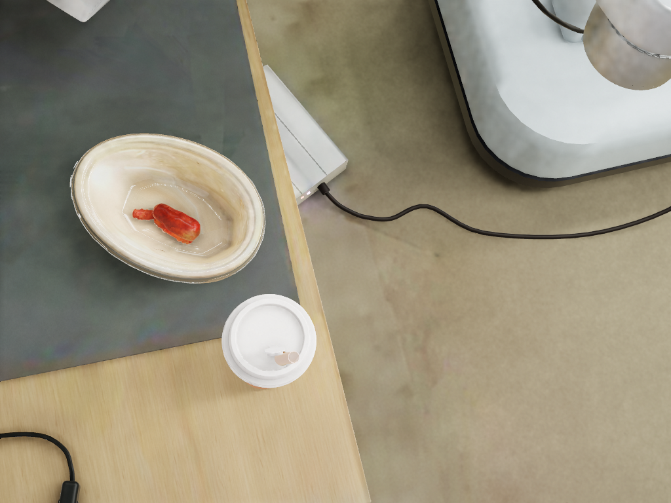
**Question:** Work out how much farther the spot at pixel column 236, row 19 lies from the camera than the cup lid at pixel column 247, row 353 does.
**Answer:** Depth difference is 0.29 m.

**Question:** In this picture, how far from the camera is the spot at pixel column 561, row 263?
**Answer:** Depth: 2.04 m.

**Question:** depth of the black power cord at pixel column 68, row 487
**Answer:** I'd estimate 1.13 m.

